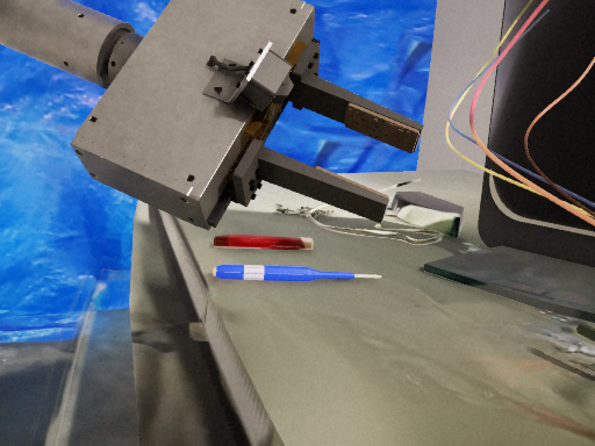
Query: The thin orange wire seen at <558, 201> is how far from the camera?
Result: 31.1 cm.
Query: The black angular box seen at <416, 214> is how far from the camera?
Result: 89.8 cm.
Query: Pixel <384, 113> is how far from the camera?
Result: 37.8 cm.
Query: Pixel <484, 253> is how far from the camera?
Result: 73.6 cm.
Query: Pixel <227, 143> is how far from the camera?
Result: 36.0 cm.
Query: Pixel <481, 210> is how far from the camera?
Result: 79.6 cm.
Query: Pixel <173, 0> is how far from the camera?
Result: 40.0 cm.
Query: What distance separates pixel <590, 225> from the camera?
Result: 65.0 cm.
